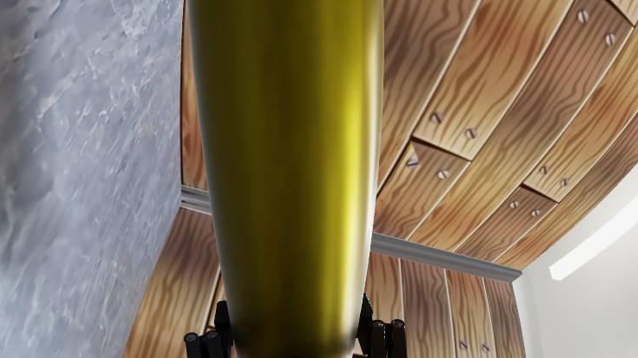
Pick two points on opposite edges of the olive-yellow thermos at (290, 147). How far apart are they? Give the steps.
True size ~ 5.8 cm
Edge pixels: (203, 154), (380, 141)
Apparent size = sqrt((380 - 203)**2 + (154 - 141)**2) = 177 px
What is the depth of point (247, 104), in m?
0.086
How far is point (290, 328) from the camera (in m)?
0.125
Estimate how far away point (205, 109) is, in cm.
9.7
